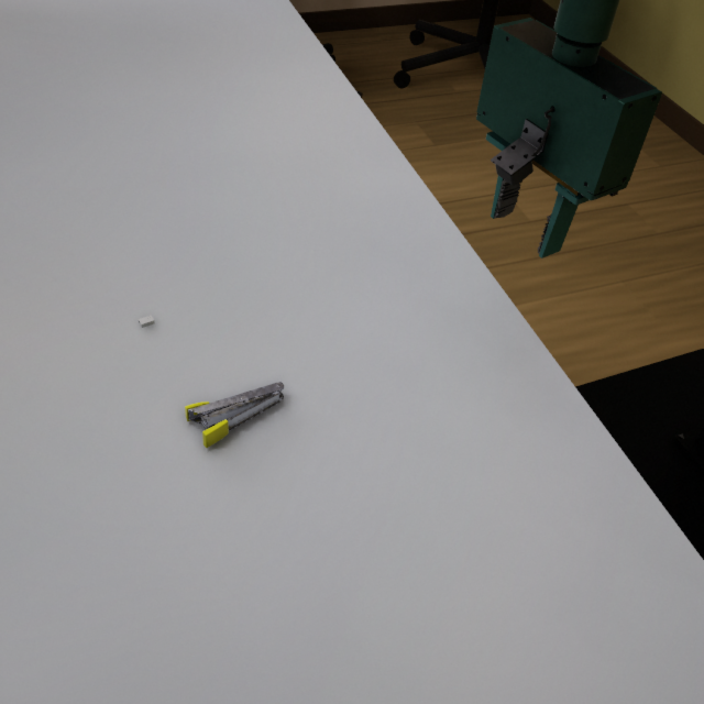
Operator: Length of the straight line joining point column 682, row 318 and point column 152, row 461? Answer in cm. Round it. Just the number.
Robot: 168
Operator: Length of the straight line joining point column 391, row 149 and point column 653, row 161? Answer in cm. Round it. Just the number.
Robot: 178
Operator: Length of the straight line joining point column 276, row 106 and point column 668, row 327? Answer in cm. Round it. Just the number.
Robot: 127
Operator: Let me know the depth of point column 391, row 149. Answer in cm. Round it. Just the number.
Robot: 106
